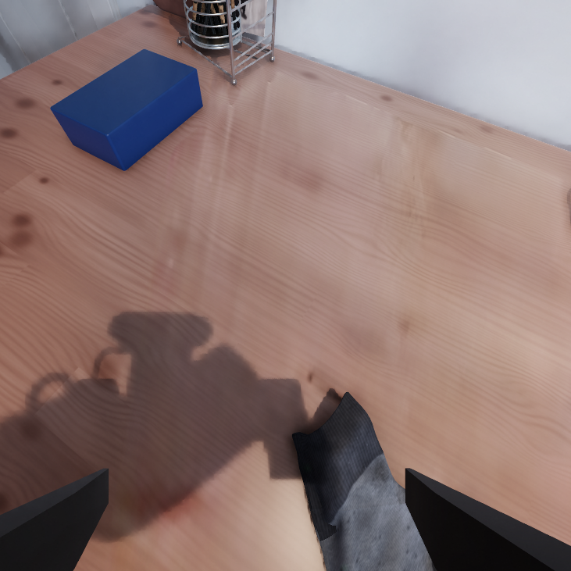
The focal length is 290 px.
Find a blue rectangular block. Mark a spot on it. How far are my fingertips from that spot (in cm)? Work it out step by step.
Where the fingertips would meet: pixel (256, 490), depth: about 8.5 cm
Blue rectangular block: pixel (139, 115), depth: about 31.2 cm
Ahead = object depth - fingertip depth = 31.2 - 8.5 = 22.7 cm
Right of the fingertips: about -13.5 cm
Down from the fingertips: about -25.7 cm
Distance = sqrt(ahead^2 + right^2 + down^2) = sqrt(22.7^2 + (-13.5)^2 + (-25.7)^2) = 36.9 cm
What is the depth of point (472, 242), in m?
0.297
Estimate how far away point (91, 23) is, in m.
0.643
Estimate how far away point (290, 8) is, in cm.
43.0
